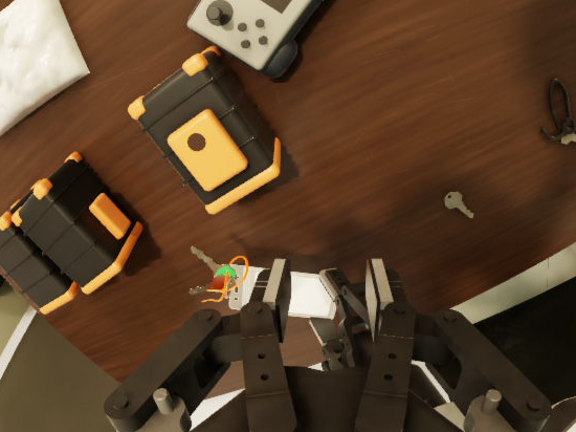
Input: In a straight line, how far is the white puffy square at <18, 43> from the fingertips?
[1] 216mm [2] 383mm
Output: [2] 383mm
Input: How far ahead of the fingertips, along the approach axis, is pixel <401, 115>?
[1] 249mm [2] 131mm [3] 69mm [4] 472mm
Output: [1] 249mm
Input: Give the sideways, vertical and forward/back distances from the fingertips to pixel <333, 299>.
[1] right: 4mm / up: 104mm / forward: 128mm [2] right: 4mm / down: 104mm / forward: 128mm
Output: [2] right: 4mm / down: 104mm / forward: 128mm
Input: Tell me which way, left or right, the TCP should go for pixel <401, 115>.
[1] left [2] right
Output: [2] right
